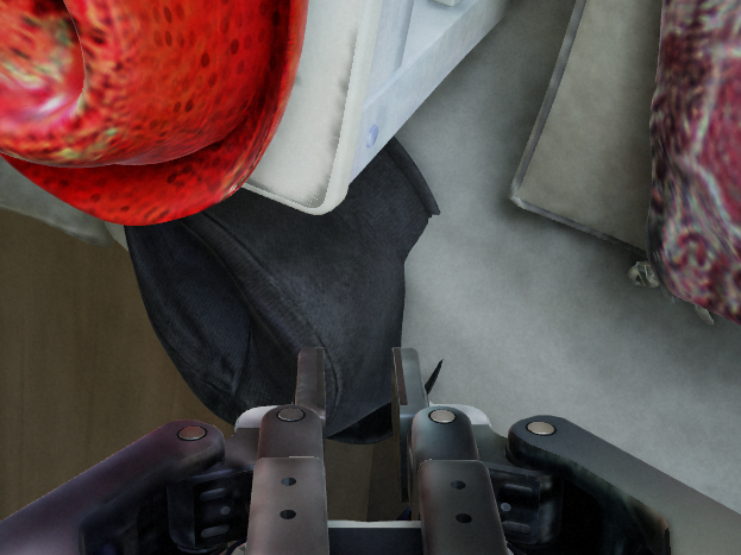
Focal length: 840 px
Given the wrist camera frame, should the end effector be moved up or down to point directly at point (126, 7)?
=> up
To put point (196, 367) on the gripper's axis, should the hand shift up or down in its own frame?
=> down
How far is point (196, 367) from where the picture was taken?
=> 0.521m
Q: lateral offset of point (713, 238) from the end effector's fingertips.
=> right by 0.151m
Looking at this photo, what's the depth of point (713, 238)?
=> 0.348m
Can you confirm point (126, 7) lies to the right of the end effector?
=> no
